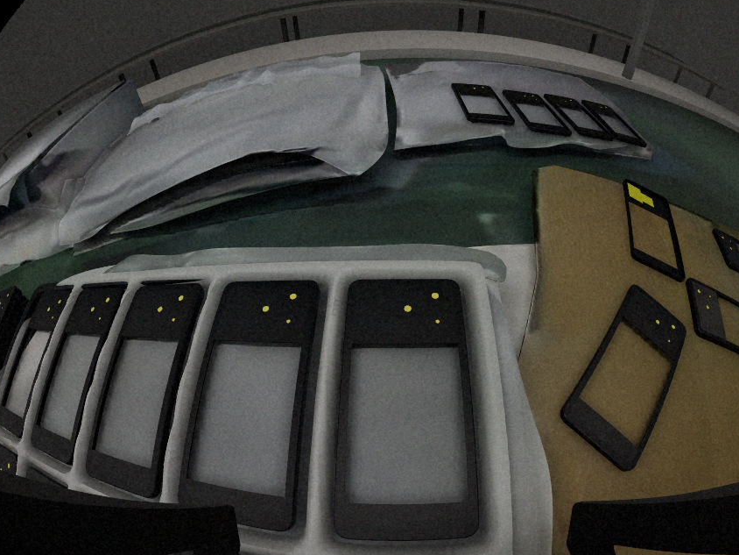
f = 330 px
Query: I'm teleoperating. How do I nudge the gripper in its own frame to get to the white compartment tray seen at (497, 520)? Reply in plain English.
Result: The hand-frame displacement from the fingertips to the white compartment tray seen at (497, 520) is 4.9 cm to the right, 3.9 cm down and 7.6 cm forward.
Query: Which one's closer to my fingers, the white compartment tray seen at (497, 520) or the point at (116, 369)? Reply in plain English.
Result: From the fingertips, the nearer of the white compartment tray seen at (497, 520) and the point at (116, 369) is the white compartment tray seen at (497, 520).
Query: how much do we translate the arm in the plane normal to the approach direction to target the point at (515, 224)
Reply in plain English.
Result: In the plane normal to the approach direction, the tool must move to align with the point at (515, 224) by 13.4 cm to the right and 19.0 cm up.
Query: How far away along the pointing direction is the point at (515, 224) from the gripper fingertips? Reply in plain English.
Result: Looking down the gripper's axis, the fingertips are behind the point at (515, 224) by 26.7 cm.
